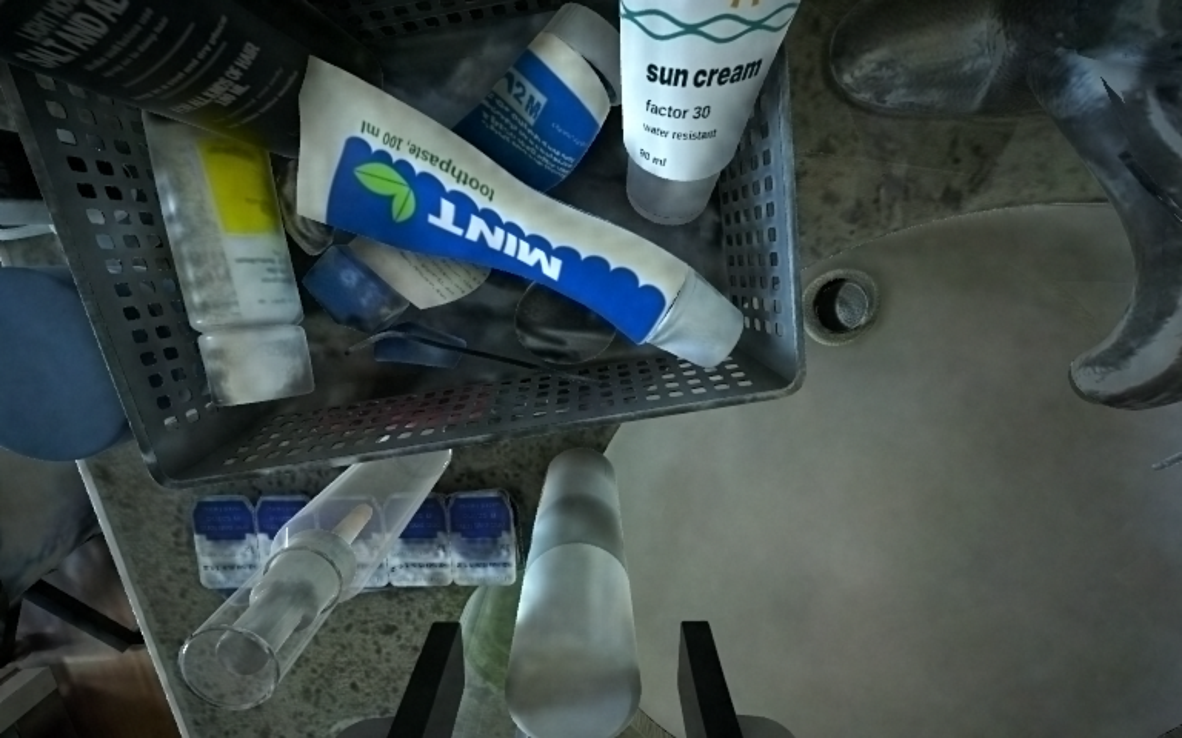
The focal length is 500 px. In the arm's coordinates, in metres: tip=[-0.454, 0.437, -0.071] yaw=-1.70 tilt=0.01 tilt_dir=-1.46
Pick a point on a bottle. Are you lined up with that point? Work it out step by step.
Bottle: pixel (194, 174)
Where the gripper would land: (574, 587)
Gap right in the image ≈ -0.128 m
Gap up in the image ≈ 0.131 m
Image right, in the arm's axes = (cos(yaw), sin(yaw)) = (cos(-1.70), sin(-1.70)) = (-0.129, -0.992)
Image up, in the arm's axes = (-sin(yaw), cos(yaw)) = (0.992, -0.129)
Move = gap right · image right + gap up · image up = -0.128 · (-0.129, -0.992) + 0.131 · (0.992, -0.129) = (0.146, 0.110) m
Target = tip + move = (-0.454, 0.437) + (0.146, 0.110) = (-0.308, 0.547) m
Length of the move = √(0.146² + 0.110²) = 0.183 m
Lined up (within 0.02 m)? 0.183 ≥ 0.02, so no
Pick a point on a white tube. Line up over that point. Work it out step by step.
White tube: pixel (684, 102)
Where the gripper would land: (574, 587)
Gap right in the image ≈ 0.032 m
Gap up in the image ≈ 0.147 m
Image right, in the arm's axes = (cos(yaw), sin(yaw)) = (cos(-1.70), sin(-1.70)) = (-0.129, -0.992)
Image up, in the arm's axes = (-sin(yaw), cos(yaw)) = (0.992, -0.129)
Move = gap right · image right + gap up · image up = 0.032 · (-0.129, -0.992) + 0.147 · (0.992, -0.129) = (0.142, -0.051) m
Target = tip + move = (-0.454, 0.437) + (0.142, -0.051) = (-0.312, 0.386) m
Length of the move = √(0.142² + (-0.051)²) = 0.151 m
Lined up before the move (within 0.02 m)? 0.151 ≥ 0.02, so no
